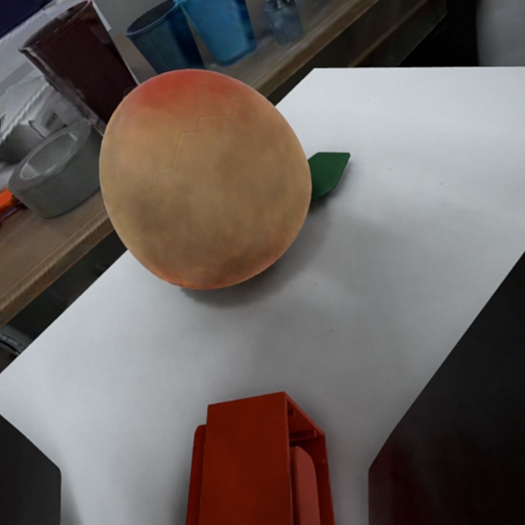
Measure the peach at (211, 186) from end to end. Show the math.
Physical span ≈ 6.7 cm
Opposite edges: (110, 119), (293, 241)
Span in the image = √((293 - 110)² + (241 - 119)²) = 220 px
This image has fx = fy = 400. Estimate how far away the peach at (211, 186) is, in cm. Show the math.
Distance from the camera = focal length · physical span / span in the image = 400 · 6.7 / 220 = 12.2 cm
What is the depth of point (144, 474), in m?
0.13
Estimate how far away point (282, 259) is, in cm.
15.7
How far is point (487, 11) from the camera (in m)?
0.64
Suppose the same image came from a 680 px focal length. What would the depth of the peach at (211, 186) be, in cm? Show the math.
Distance from the camera = focal length · physical span / span in the image = 680 · 6.7 / 220 = 20.7 cm
